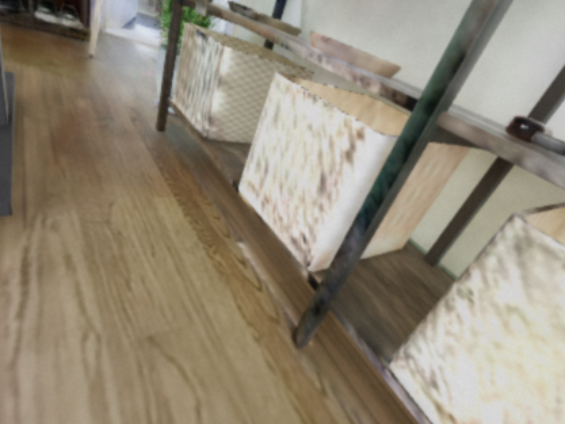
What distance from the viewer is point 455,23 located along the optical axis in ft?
2.07

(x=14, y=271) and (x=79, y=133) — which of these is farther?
(x=79, y=133)

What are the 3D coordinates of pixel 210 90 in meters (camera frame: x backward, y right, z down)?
(-0.792, -0.176, -0.307)

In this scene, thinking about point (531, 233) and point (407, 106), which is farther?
point (407, 106)

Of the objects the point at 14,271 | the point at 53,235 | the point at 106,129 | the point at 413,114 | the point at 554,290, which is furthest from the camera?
the point at 106,129

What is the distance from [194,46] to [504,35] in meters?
0.71

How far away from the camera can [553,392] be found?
0.27m

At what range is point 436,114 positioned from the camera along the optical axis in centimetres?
32.6

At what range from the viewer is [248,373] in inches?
18.45

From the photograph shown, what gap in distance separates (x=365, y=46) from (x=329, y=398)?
0.81 meters

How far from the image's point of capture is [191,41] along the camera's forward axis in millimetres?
855

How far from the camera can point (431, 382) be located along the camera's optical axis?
1.173 feet

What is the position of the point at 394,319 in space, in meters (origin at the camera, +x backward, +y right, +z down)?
(-0.488, 0.180, 0.169)

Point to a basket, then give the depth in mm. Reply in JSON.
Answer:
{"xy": [564, 347], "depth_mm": 259}

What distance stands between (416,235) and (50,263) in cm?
72.6

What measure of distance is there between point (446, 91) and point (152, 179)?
0.71 m

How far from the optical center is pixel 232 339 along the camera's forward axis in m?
0.51

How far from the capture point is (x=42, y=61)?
1265 mm

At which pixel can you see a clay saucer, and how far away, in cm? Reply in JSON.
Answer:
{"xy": [384, 71], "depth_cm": 52.6}
